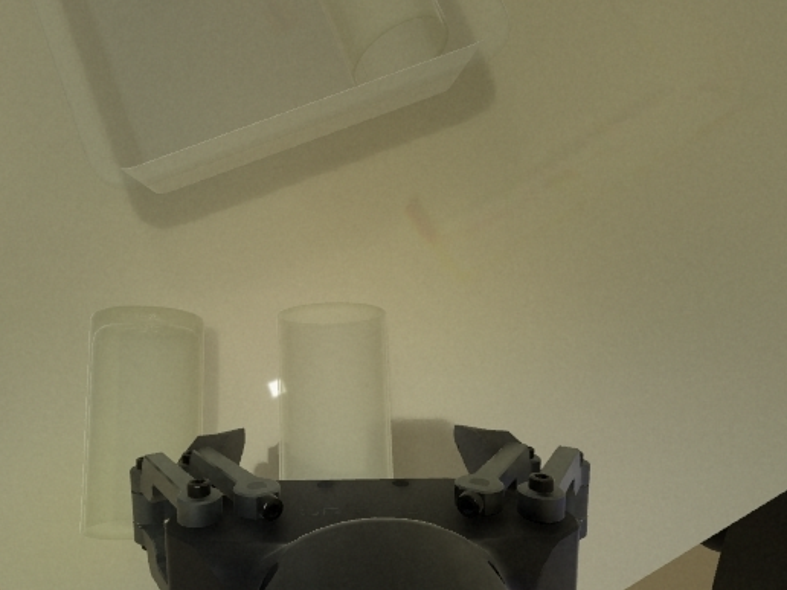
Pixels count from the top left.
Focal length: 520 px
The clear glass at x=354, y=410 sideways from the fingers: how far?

Right 5 mm.

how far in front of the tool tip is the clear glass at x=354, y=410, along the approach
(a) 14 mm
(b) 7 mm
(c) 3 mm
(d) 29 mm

(d)

